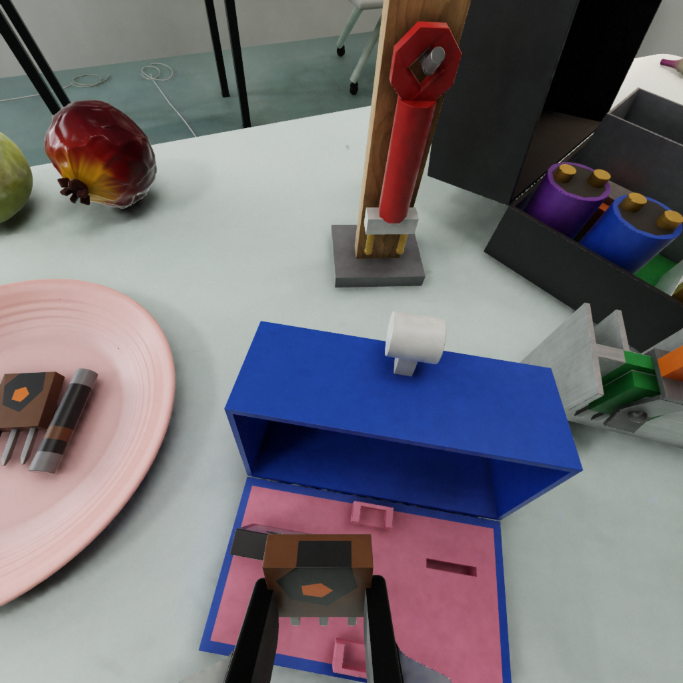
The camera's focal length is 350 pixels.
closer to camera (the furniture at (358, 9) vs the side table at (18, 49)):
the side table
depth at the brown block at (29, 399):
8.2 in
range delta the dark red pomegranate at (125, 173) minus the spot at (115, 385):
1.8 in
farther one between the spot at (466, 270) and the spot at (230, 155):
the spot at (230, 155)
the spot at (154, 243) depth beyond the spot at (333, 387):
6.0 in
the spot at (53, 239) camera distance:
11.5 in
